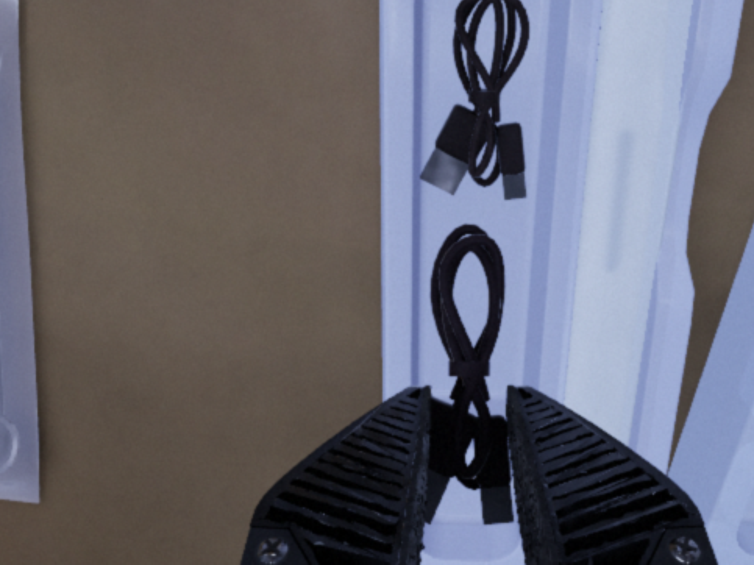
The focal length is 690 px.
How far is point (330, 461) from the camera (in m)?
0.128
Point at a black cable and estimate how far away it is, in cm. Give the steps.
Position in the image: (495, 498)
Edges: (469, 223), (469, 488)
Size in pixels = 488 − 223 = 265 px
Actual size ≈ 6.2 cm
Depth = focal length × actual size ÷ size in pixels = 690 × 6.2 ÷ 265 = 16.1 cm
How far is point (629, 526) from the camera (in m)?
0.114
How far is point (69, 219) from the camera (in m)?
0.230
